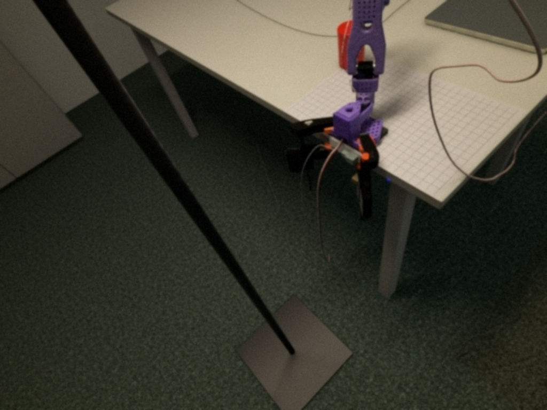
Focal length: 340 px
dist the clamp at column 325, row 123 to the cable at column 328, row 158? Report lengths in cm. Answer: 8
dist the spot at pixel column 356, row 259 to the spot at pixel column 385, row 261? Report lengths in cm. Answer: 32
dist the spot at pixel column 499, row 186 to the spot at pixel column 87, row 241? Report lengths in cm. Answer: 191
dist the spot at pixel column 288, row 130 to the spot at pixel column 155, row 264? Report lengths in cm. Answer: 98
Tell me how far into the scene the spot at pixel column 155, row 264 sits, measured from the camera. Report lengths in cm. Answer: 154
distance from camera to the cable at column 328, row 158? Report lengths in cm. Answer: 74
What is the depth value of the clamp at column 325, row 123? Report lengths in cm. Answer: 72
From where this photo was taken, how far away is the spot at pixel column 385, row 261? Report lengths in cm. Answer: 104
